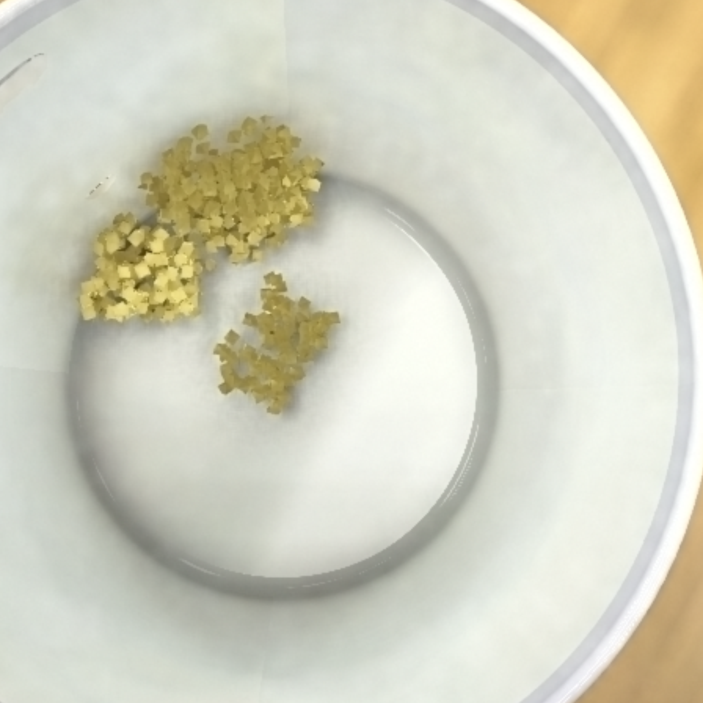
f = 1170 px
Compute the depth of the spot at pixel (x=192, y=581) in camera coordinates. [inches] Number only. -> 6.5
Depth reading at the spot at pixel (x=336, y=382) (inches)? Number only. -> 6.7
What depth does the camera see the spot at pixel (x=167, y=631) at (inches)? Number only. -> 5.4
